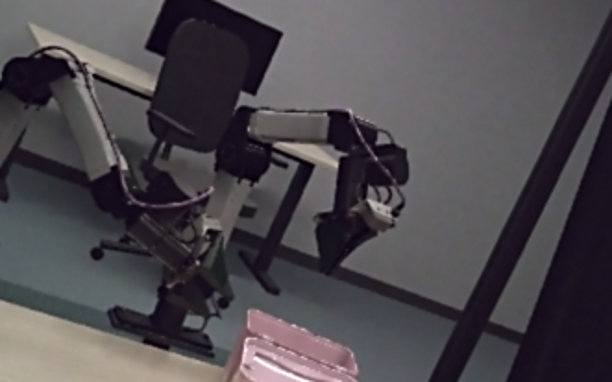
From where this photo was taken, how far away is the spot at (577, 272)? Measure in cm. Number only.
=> 323
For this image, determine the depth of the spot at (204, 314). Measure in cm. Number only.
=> 196
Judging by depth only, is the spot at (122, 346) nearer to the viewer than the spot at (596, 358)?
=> Yes
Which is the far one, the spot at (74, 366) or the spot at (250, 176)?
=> spot at (250, 176)
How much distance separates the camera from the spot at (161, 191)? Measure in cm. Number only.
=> 191
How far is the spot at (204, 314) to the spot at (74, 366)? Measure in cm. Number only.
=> 24
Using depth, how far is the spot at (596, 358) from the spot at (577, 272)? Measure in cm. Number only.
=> 28
